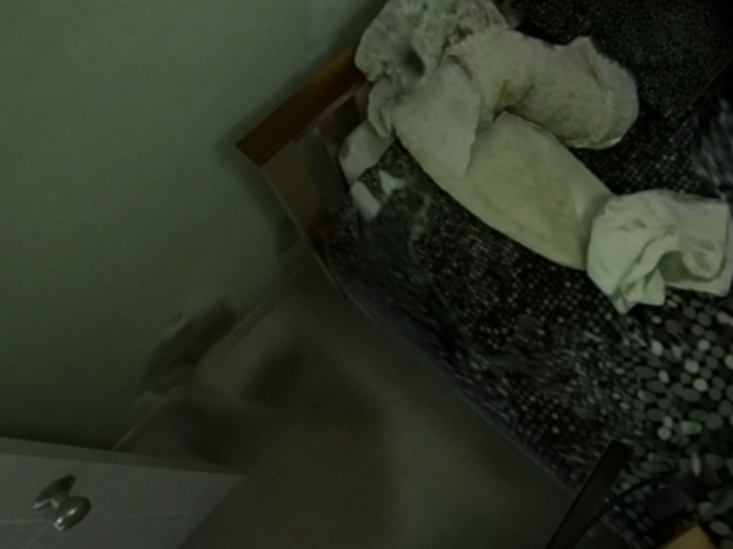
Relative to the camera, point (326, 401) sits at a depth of 2.0 metres.
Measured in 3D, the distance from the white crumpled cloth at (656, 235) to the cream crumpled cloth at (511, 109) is 0.4 metres.
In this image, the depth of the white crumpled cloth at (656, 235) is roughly 1.1 metres.
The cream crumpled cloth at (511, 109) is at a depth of 1.2 metres.
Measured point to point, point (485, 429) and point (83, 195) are 1.2 metres apart.
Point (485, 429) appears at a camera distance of 1.9 metres.
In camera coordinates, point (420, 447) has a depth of 1.9 metres.
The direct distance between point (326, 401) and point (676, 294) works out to 1.1 metres.
